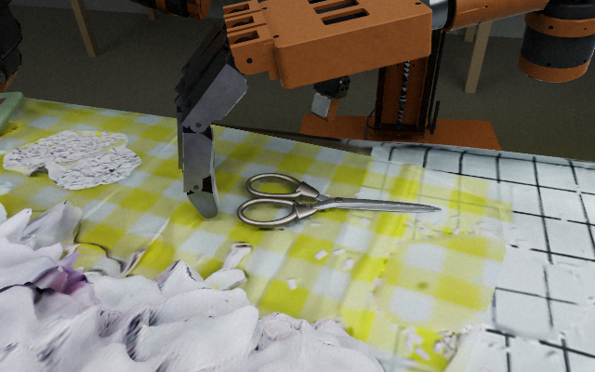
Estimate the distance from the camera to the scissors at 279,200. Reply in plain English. From the lens, the scissors at 279,200 are about 434 mm away.
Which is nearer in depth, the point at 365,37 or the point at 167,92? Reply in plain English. Of the point at 167,92 and the point at 365,37, the one nearer the lens is the point at 365,37.
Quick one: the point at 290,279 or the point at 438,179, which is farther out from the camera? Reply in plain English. In this photo, of the point at 438,179 and the point at 290,279, the more distant one is the point at 438,179.
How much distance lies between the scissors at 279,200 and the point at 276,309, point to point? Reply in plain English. Going straight from the scissors at 279,200 to the point at 276,309 covers 121 mm.
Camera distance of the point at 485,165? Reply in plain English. The distance between the camera and the point at 485,165 comes out to 485 mm.
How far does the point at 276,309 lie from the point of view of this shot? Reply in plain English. The point at 276,309 sits 345 mm from the camera.
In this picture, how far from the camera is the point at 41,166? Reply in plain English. The depth of the point at 41,166 is 489 mm.
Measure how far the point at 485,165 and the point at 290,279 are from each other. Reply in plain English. The direct distance between the point at 485,165 and the point at 290,279 works out to 263 mm.
